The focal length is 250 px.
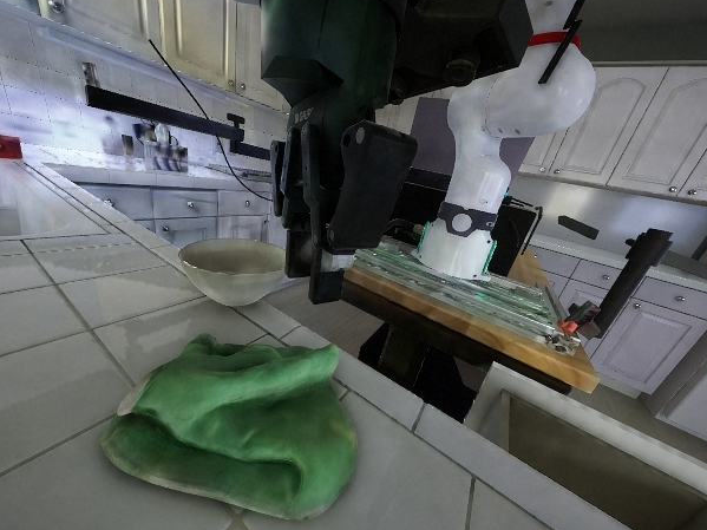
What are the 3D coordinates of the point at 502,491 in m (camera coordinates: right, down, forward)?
(0.104, 0.159, 0.168)

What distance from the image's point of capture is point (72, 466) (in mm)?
141

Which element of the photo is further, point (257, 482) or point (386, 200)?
point (257, 482)

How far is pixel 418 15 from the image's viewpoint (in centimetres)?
14.4

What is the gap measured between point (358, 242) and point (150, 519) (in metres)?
0.179

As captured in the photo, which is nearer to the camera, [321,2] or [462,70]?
[321,2]

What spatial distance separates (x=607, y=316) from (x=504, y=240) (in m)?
0.268

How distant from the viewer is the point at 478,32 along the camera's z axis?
0.136 meters

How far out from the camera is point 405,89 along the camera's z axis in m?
0.200

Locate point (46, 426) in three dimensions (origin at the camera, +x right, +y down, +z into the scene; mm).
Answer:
(-193, 102, 157)

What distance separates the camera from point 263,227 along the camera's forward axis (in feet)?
5.643

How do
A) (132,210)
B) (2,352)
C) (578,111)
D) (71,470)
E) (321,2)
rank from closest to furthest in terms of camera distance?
(321,2) → (71,470) → (2,352) → (578,111) → (132,210)

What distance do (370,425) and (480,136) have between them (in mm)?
530

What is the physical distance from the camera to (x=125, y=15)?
3.618 ft

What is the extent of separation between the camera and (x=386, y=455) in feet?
0.583

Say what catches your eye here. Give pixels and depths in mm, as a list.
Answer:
- green cloth [257, 399]: 175 mm
- beige bowl [222, 262]: 351 mm

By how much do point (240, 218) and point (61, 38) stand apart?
100.4 centimetres

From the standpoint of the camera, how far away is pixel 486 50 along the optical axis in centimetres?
14.4
